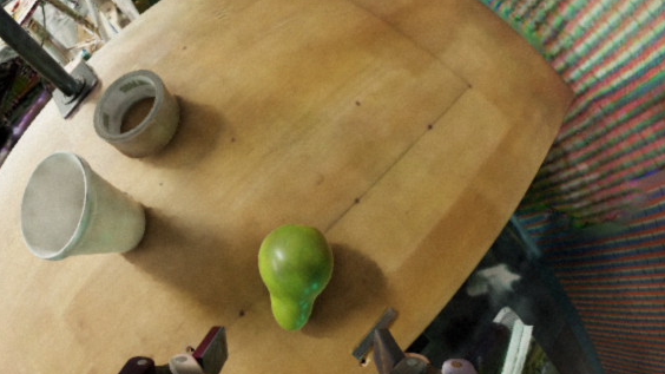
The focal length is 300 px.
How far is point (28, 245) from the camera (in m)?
0.164
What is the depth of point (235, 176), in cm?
29.5
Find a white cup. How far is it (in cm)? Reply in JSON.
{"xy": [56, 205], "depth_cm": 20.8}
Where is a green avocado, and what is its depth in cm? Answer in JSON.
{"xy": [307, 264], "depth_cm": 22.2}
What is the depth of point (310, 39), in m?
0.323
